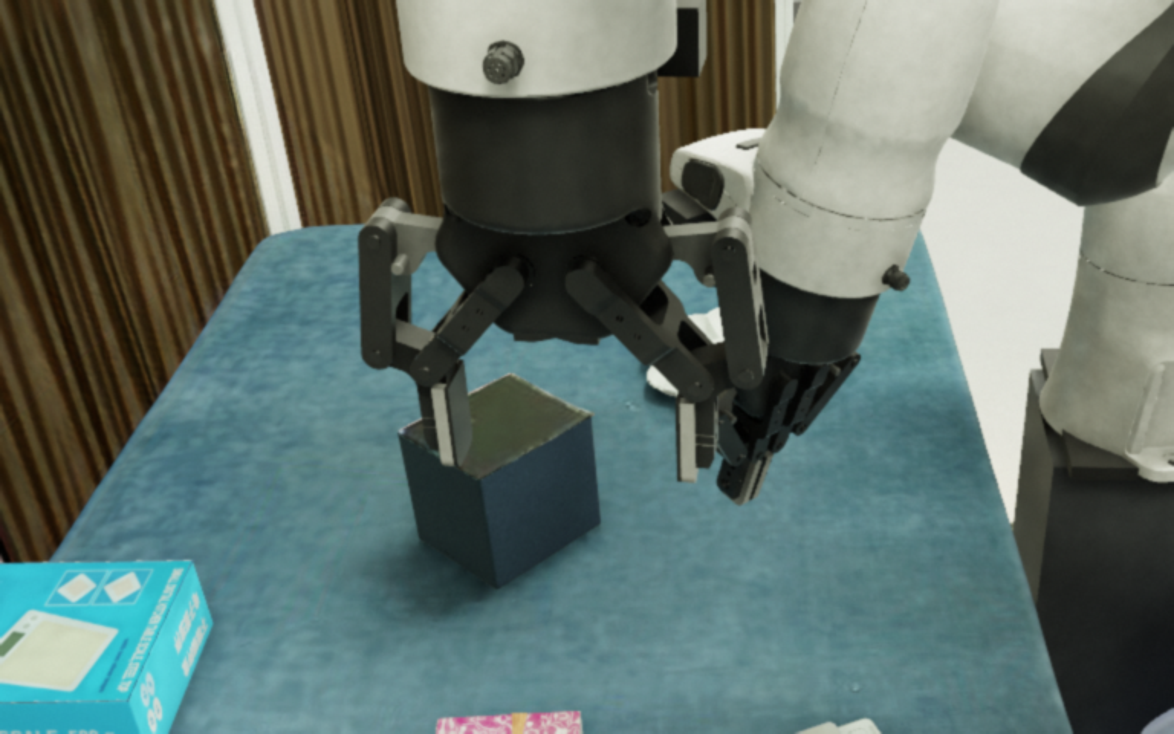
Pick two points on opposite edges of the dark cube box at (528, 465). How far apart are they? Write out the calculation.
True size ≈ 15.0 cm
Edge pixels: (417, 525), (592, 432)
Size in pixels = √((592 − 417)² + (525 − 432)²) = 198 px
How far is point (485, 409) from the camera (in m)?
0.92
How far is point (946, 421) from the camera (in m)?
1.03
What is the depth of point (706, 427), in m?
0.47
